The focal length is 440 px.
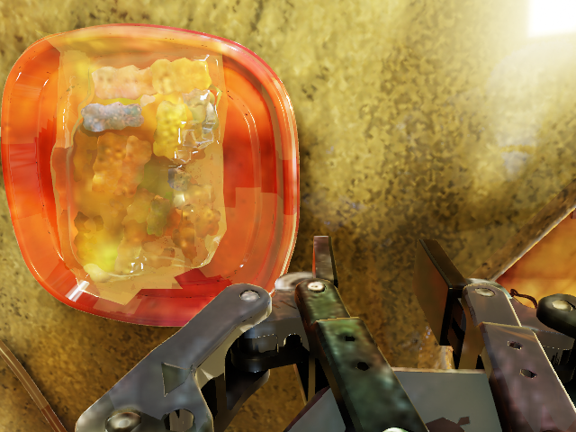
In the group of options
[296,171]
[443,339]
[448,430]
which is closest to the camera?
[448,430]

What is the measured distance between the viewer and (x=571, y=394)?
0.385 feet

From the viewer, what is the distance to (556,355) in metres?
0.118

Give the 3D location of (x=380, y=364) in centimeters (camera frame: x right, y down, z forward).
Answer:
(1.8, 2.9, 8.7)

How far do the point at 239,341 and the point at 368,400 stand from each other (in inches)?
2.01

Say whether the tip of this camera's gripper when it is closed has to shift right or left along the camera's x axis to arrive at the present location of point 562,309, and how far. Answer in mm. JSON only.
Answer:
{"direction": "right", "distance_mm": 40}

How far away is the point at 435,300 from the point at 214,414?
0.258 ft

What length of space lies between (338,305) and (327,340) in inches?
0.86

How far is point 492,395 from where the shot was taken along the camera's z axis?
0.087 meters

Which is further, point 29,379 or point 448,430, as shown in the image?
point 29,379

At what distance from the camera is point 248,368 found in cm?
12.0

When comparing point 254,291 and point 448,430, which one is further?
point 254,291

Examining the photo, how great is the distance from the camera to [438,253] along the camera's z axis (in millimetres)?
152

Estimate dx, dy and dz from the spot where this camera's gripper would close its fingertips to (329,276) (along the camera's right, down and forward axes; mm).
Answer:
(-20, 1, -37)

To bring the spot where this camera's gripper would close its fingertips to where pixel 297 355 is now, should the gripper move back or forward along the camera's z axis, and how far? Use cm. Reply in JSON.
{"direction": "back", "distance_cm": 4.7}

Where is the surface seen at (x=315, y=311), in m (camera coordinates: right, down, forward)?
(0.007, 0.024, 0.111)

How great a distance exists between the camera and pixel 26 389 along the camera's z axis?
0.284 m

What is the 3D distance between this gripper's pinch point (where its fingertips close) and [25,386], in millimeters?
249

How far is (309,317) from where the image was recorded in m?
0.109

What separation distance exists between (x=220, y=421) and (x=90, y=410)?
0.036 meters

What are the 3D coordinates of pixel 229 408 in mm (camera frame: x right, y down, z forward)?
(-15, 49, 111)

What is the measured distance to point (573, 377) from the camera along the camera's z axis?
0.403 ft

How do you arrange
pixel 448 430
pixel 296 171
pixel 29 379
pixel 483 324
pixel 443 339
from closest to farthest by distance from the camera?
pixel 448 430 < pixel 483 324 < pixel 443 339 < pixel 296 171 < pixel 29 379

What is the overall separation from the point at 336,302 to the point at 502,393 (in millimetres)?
45

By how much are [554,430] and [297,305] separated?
0.065 metres

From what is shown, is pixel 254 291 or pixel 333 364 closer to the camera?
pixel 333 364

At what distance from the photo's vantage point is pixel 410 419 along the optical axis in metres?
0.073
